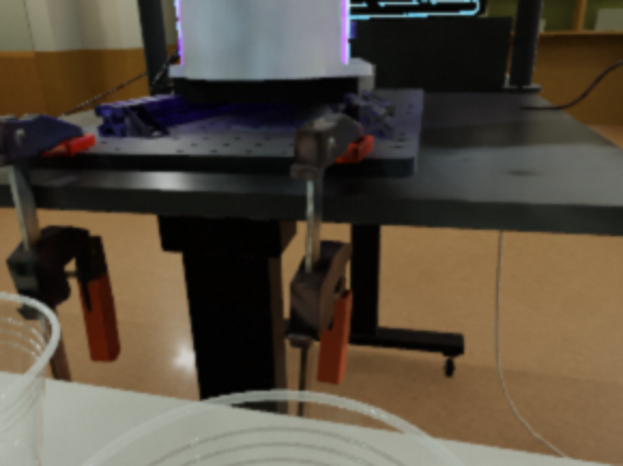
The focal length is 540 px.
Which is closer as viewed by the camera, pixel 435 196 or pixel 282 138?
pixel 435 196

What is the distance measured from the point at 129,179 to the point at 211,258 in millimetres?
98

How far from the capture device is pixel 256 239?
407mm

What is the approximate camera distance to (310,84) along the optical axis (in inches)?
18.76

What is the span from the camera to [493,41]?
0.791 meters

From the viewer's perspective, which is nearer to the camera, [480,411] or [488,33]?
[488,33]

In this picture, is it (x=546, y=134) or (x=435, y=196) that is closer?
(x=435, y=196)

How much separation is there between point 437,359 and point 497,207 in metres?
1.441

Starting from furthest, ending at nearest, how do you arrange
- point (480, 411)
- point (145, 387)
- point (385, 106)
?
point (145, 387) > point (480, 411) > point (385, 106)

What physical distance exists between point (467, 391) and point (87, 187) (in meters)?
1.375

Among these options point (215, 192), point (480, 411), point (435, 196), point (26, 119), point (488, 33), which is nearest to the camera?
point (435, 196)

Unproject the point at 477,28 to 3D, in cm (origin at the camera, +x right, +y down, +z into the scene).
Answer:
(23.5, -29.0, 78.9)

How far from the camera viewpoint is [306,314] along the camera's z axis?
12.21 inches

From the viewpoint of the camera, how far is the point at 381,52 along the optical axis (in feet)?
2.711

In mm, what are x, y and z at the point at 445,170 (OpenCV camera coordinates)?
(89, -41, 364)

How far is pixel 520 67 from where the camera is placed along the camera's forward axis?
791 mm

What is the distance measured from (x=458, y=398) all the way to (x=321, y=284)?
1.308 m

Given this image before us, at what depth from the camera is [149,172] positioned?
379 millimetres

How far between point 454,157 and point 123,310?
5.870ft

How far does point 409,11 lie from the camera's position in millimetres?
807

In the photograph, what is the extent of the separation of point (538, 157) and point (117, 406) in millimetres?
324

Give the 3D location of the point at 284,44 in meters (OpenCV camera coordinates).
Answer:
(-0.023, -0.147, 0.428)

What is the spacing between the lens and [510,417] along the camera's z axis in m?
1.395
